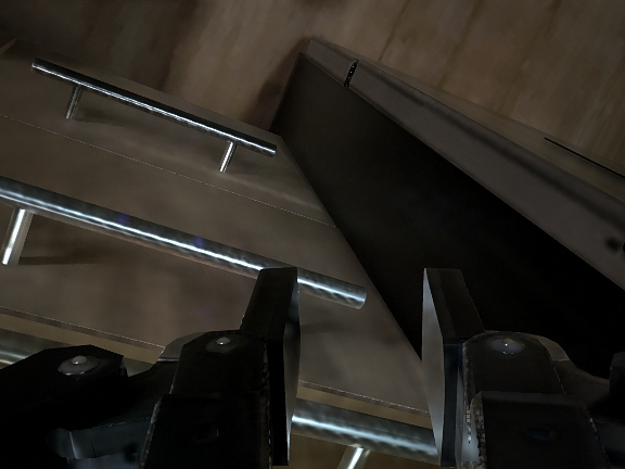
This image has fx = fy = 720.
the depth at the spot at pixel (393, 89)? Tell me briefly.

I'd say 60.0cm.

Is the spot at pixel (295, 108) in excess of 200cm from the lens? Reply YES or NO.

NO

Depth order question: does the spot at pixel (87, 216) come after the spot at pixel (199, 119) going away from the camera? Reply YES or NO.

NO

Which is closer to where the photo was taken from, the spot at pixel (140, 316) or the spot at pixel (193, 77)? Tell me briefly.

The spot at pixel (140, 316).

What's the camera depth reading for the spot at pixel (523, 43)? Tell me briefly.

Approximately 103.0cm.

